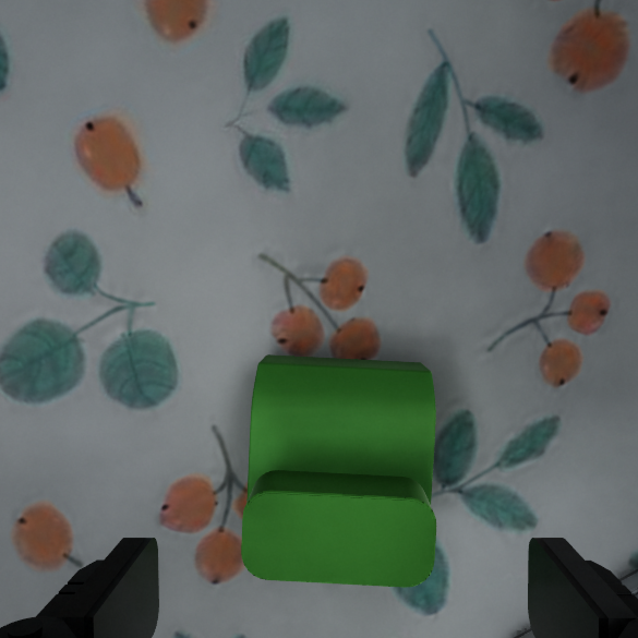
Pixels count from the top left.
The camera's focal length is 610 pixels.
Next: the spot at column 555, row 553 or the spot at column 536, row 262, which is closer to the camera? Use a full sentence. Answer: When the spot at column 555, row 553 and the spot at column 536, row 262 are compared by distance to the camera, the closer is the spot at column 555, row 553.
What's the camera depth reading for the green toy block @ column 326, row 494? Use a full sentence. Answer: Along the camera's viewing axis, the green toy block @ column 326, row 494 is 18.3 centimeters out.
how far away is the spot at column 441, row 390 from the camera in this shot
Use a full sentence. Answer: From where the picture was taken, the spot at column 441, row 390 is about 23.9 centimeters away.
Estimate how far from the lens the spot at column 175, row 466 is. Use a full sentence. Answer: Measured from the camera, the spot at column 175, row 466 is 24.4 centimeters away.
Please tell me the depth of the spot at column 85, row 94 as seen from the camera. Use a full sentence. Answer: Seen from the camera, the spot at column 85, row 94 lies at a depth of 23.7 centimeters.
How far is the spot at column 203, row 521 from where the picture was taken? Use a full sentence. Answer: From the viewpoint of this photo, the spot at column 203, row 521 is 24.5 centimeters away.
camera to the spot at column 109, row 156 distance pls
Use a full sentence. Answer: Measured from the camera, the spot at column 109, row 156 is 23.8 centimeters away.
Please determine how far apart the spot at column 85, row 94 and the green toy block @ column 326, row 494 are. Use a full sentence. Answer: The spot at column 85, row 94 and the green toy block @ column 326, row 494 sit about 17.5 centimeters from each other.
